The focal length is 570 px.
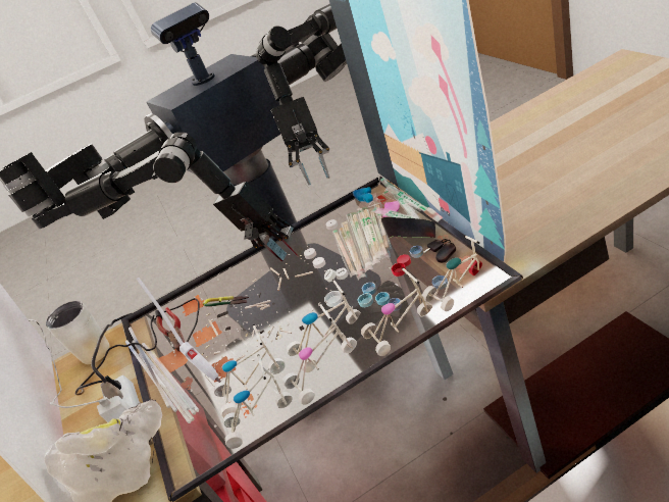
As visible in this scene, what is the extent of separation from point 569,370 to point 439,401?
0.439m

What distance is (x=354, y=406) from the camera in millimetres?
2028

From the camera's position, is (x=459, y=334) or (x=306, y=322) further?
(x=459, y=334)

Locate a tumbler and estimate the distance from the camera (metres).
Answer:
[82, 343], 1.342 metres

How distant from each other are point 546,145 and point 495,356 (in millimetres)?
577

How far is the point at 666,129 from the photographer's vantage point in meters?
1.388

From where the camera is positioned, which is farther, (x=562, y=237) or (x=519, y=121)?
(x=519, y=121)

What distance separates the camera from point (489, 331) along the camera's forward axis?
1334 millimetres

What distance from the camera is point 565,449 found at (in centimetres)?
164.1

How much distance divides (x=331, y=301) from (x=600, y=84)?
3.484 feet

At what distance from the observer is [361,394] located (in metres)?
2.059

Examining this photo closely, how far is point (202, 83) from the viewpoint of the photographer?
1592mm

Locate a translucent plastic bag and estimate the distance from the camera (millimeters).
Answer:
(119, 468), 1007 millimeters

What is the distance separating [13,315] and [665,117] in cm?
166.5

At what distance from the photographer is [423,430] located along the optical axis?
186.4 centimetres

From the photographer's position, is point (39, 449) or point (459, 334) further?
point (459, 334)

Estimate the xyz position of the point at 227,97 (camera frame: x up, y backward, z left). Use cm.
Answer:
(42.6, -158.8, 29.6)

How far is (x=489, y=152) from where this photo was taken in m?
1.047

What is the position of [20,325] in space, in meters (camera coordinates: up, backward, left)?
(-0.177, -1.354, 0.738)
